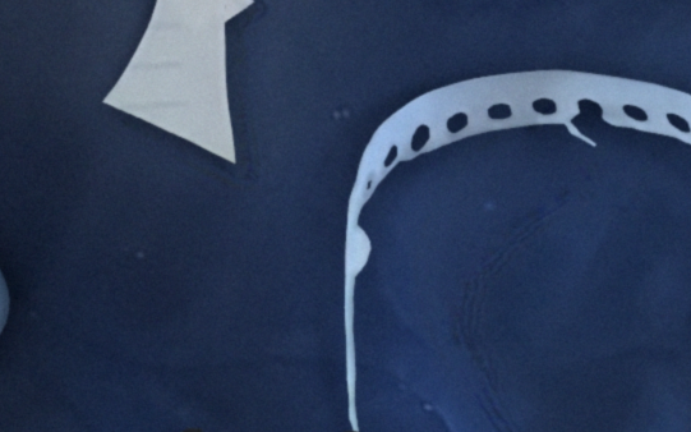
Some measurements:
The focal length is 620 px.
The distance from the camera to the point at [538, 164] comes out to 14.1 cm.
The distance from the camera to the curved perforated strip near [371, 165] comes out to 12.7 cm.
The distance from the camera to the point at [0, 338] comes out to 14.8 cm.
